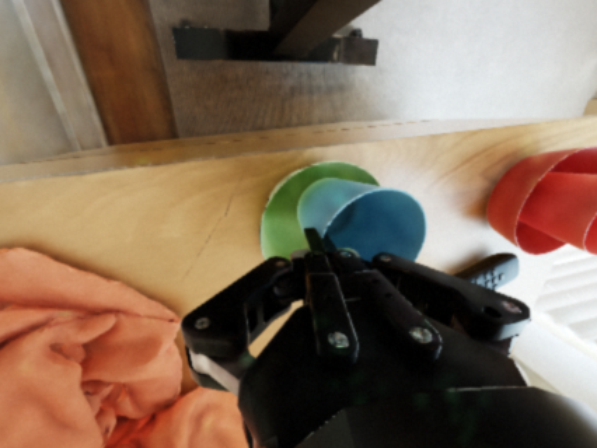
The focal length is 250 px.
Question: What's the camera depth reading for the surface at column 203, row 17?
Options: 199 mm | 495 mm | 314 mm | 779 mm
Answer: 779 mm

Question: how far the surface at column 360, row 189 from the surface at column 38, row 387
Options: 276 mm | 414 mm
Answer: 276 mm

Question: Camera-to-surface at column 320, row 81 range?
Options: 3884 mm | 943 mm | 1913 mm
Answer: 943 mm

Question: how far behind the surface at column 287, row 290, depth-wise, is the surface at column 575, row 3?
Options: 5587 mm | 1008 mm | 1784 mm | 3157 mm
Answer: 1008 mm

